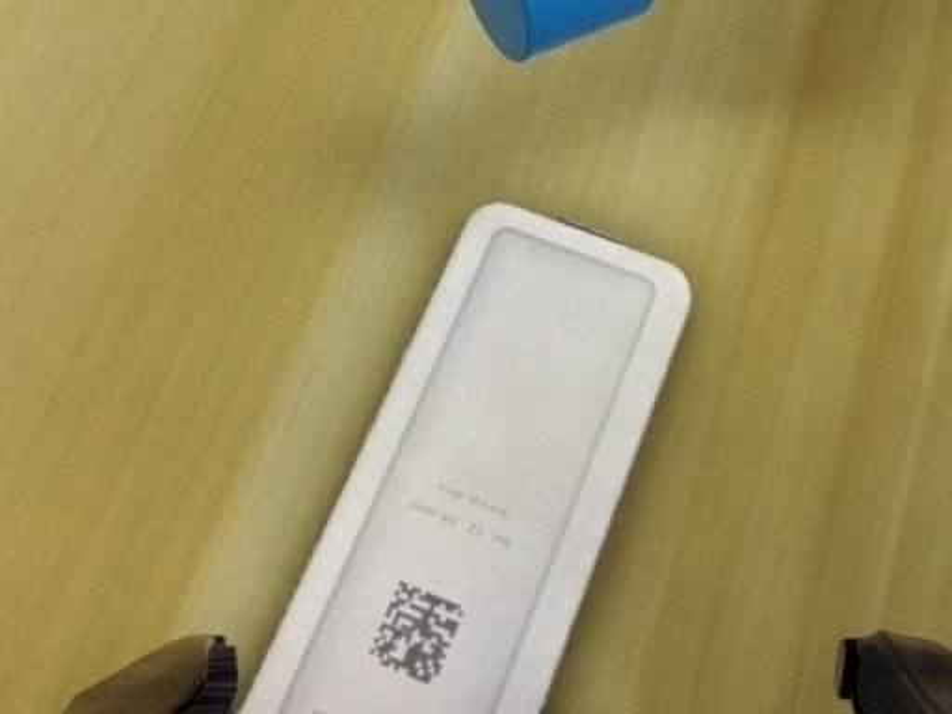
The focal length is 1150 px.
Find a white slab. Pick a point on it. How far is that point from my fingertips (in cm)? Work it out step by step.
Where the fingertips would meet: at (557, 650), depth ≈ 10.4 cm
White slab: at (564, 413), depth ≈ 21.4 cm
Forward = object depth - fingertip depth = 21.4 - 10.4 = 11.0 cm
Right of the fingertips ≈ 0.9 cm
Down from the fingertips ≈ -1.6 cm
Total distance = √(forward² + right² + down²) = √(11.0² + 0.9² + (-1.6)²) = 11.2 cm
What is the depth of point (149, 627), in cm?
21.1
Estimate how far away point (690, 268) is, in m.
0.24
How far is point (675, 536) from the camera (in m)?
0.22
